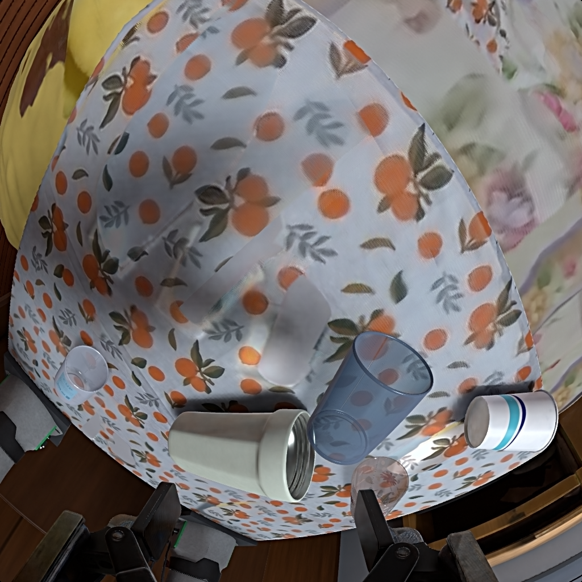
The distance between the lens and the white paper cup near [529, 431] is 17.3cm.
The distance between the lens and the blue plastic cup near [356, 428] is 17.8cm.
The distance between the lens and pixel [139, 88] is 16.0cm.
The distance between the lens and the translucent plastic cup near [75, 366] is 29.9cm.
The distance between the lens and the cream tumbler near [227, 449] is 21.2cm.
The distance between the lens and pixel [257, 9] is 12.8cm.
